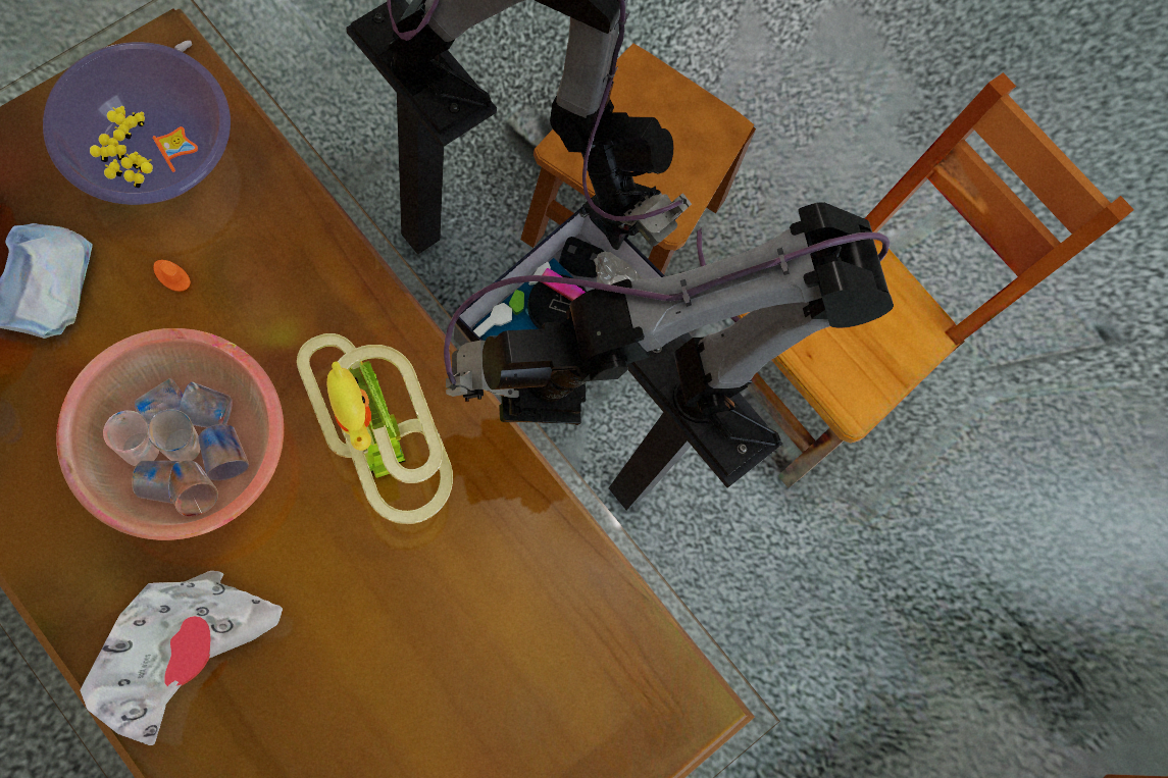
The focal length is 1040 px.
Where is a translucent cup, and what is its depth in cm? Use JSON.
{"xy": [191, 486], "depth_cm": 129.5}
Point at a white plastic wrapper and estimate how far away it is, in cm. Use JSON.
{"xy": [146, 665], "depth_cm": 119.5}
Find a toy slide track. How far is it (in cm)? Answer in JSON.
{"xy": [374, 451], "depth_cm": 126.4}
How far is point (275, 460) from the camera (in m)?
1.222
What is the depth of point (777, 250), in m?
0.983
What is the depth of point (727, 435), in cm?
135.0
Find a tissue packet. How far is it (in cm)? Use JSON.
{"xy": [29, 301], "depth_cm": 130.6}
